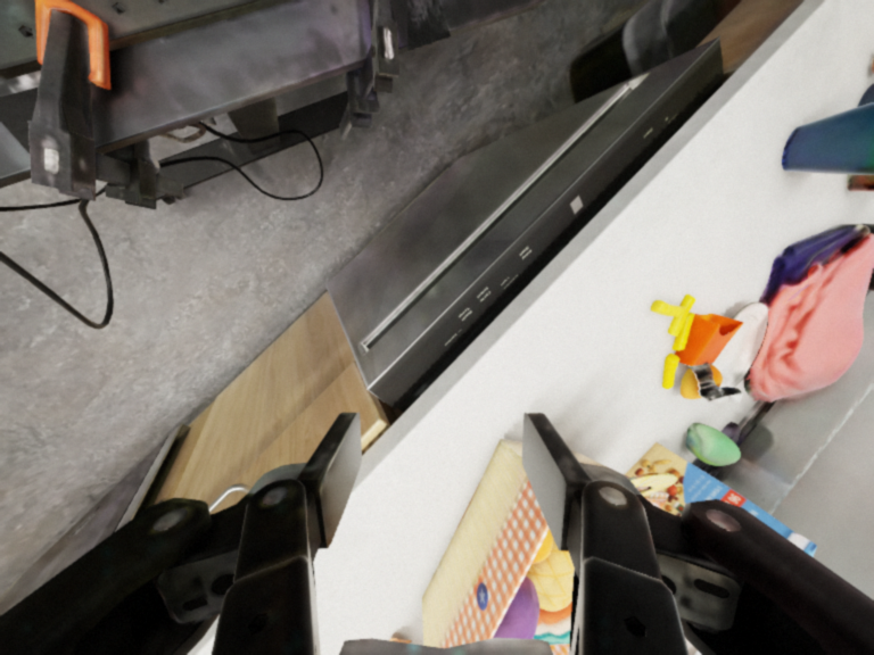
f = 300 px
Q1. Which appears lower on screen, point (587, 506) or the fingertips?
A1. Point (587, 506).

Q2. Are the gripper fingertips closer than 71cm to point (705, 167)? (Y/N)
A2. Y.

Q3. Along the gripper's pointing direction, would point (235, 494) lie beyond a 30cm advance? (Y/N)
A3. N.

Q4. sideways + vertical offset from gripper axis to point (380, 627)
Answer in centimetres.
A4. 6.6 left, 34.4 down

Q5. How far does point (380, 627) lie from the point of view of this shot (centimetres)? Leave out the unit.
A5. 34.5

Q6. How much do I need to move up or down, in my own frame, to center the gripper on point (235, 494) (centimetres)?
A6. 22.9 down

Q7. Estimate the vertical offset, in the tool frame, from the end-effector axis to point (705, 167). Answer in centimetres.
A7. 16.3 up

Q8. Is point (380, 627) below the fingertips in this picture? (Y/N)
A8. Y.

